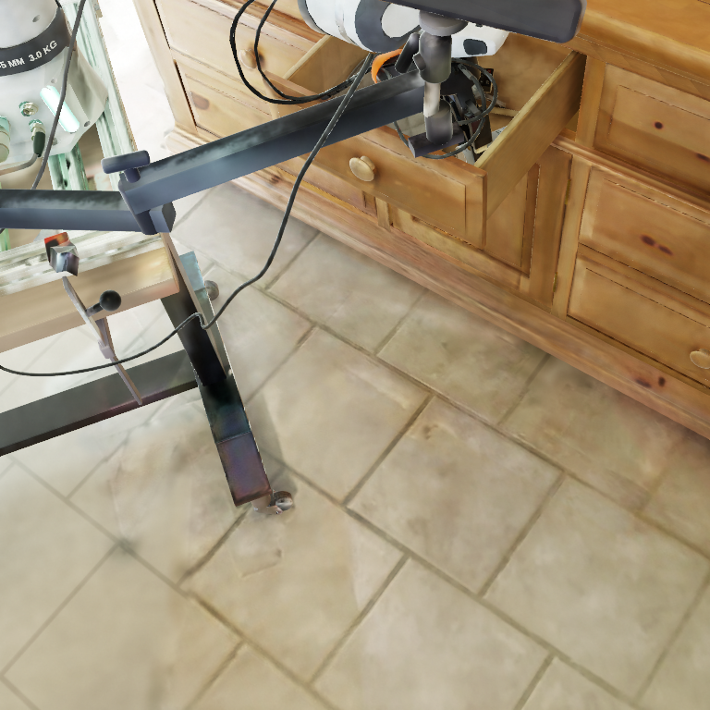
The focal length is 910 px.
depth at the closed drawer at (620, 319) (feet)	5.4
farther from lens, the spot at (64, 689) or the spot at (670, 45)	spot at (64, 689)
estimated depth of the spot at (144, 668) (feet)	5.3
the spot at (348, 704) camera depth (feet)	5.1
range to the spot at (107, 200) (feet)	2.2
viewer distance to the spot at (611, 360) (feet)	5.8
